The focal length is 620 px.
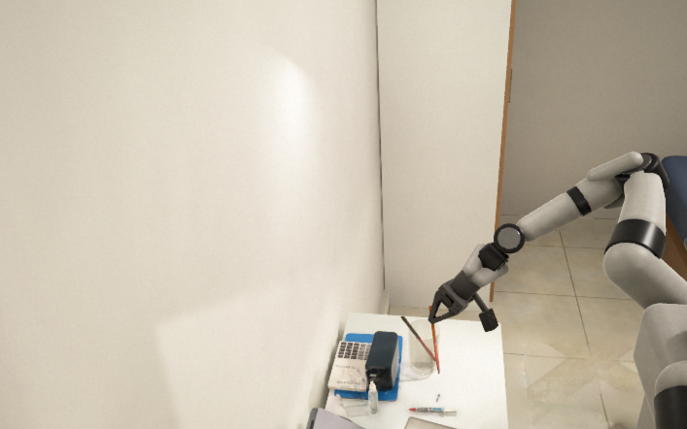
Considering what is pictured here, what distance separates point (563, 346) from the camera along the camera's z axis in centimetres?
271.7

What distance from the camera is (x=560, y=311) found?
2929 millimetres

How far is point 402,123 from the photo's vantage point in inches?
100.49

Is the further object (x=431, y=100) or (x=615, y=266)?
(x=431, y=100)

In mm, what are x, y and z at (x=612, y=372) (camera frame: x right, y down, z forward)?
(1123, 657, 2570)

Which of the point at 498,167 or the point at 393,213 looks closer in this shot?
the point at 498,167

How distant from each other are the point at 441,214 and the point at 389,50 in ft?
2.51

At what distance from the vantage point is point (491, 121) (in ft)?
8.14

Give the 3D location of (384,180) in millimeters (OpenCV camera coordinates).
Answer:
(181, -152, 2698)

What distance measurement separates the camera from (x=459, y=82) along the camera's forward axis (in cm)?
242.3

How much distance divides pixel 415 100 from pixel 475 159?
359 mm

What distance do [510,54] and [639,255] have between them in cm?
149.7

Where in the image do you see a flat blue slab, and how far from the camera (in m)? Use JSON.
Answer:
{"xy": [384, 396], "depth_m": 1.553}

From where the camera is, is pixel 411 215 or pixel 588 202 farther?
pixel 411 215

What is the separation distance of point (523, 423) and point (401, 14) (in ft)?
5.36

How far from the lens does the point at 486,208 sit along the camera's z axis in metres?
2.68

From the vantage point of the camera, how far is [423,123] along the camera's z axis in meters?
2.54

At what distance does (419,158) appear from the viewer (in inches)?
103.05
